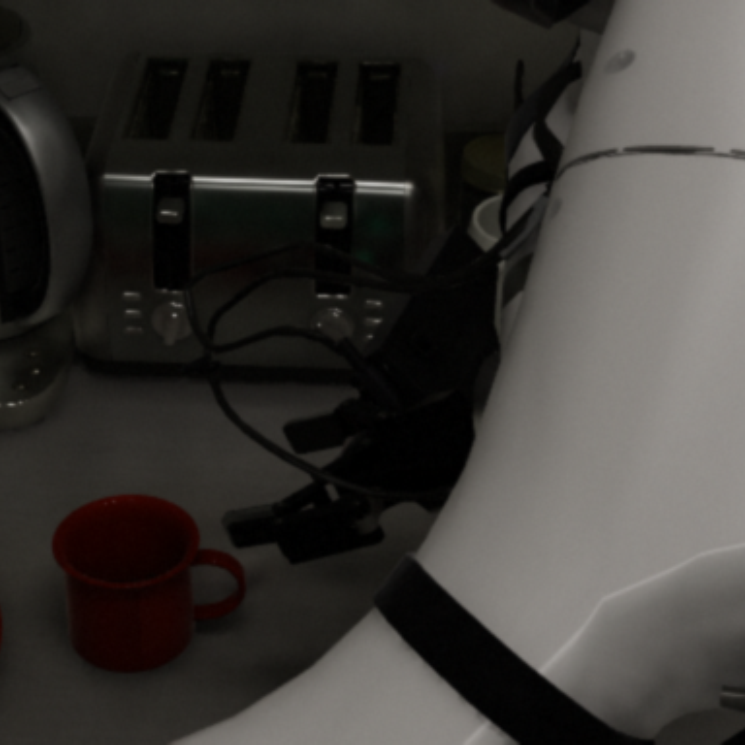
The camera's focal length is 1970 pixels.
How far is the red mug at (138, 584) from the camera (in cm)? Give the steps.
Physical span ≈ 11.0 cm
Edge pixels: (75, 508), (187, 644)
Apparent span = √((187 - 75)² + (644 - 508)²) = 176 px
Depth = focal length × physical span / apparent span = 1970 × 11.0 / 176 = 123.1 cm
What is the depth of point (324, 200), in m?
1.407
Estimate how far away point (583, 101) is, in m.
0.453
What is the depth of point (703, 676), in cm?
40.8
